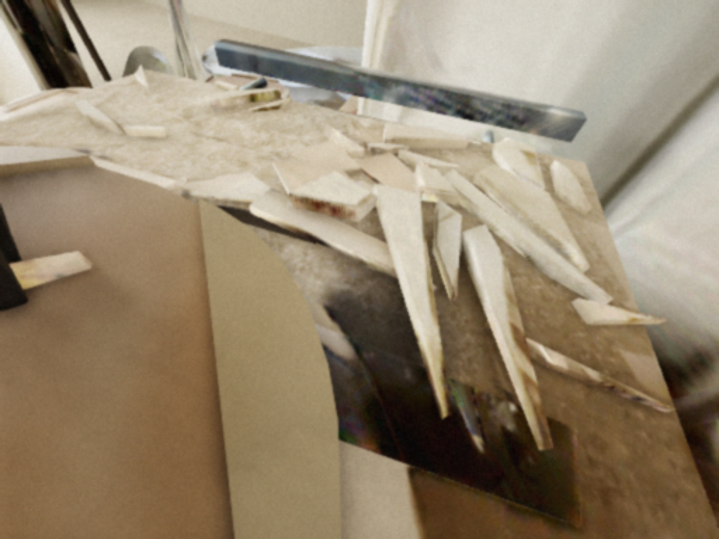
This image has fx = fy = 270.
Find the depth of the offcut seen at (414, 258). about 240 mm
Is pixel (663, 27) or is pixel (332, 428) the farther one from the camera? pixel (663, 27)
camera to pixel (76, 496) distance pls about 143 mm
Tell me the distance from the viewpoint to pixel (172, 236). about 255 mm
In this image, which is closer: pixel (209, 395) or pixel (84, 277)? pixel (209, 395)
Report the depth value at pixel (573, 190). about 359 mm
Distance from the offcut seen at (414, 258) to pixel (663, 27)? about 679 mm
